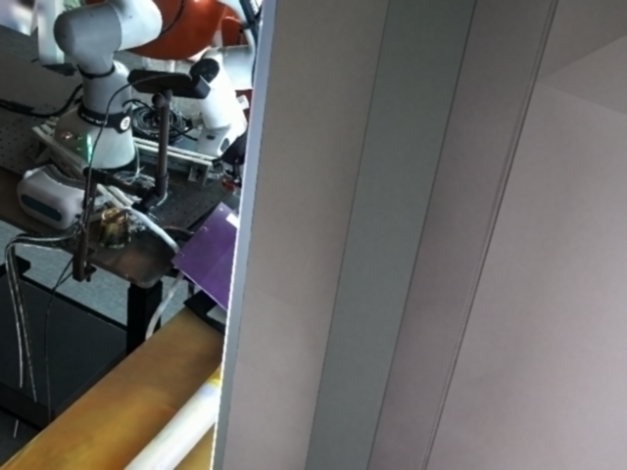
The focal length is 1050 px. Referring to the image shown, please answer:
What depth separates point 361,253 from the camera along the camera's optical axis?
1.106 meters

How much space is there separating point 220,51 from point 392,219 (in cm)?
130.2

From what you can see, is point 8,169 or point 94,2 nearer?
point 8,169

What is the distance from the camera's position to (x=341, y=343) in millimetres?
1184

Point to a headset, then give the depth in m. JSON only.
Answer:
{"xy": [67, 201], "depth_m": 2.314}

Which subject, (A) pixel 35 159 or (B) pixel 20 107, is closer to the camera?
(A) pixel 35 159

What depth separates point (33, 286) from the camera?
311.0 cm

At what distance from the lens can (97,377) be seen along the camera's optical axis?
9.397 feet

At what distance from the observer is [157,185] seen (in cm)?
200.4

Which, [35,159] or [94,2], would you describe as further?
[94,2]

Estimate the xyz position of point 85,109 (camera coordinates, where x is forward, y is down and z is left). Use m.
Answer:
(2.426, -0.292, 0.528)

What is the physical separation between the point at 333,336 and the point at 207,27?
9.904 feet

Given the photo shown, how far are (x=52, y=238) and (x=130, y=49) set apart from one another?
1930mm

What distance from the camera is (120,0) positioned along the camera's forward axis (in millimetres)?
2285

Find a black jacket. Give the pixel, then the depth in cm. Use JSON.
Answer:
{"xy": [205, 302], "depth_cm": 235.6}

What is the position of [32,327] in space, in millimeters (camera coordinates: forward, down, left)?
(2967, 263, 796)

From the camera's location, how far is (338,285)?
1.145m

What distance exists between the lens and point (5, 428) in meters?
2.911

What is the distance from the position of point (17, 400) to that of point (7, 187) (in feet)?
2.107
